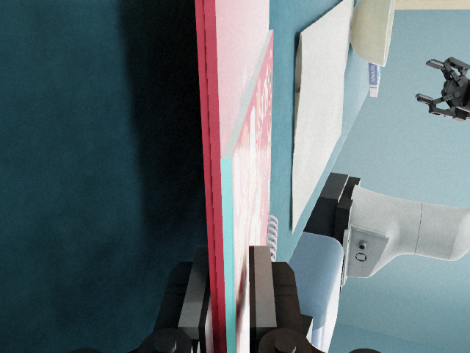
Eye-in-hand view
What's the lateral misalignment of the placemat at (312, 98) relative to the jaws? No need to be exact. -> right: 3 inches
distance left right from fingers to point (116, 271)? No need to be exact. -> left: 2 inches
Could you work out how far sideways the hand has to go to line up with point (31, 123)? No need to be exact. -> left: 2 inches
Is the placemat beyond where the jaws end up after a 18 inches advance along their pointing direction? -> no
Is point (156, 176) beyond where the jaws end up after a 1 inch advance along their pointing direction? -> yes
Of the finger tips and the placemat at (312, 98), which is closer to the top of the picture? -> the placemat at (312, 98)
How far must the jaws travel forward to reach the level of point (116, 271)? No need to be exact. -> 1 inch
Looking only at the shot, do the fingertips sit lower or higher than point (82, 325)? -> higher
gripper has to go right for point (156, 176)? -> no
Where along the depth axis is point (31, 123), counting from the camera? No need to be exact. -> 5 inches
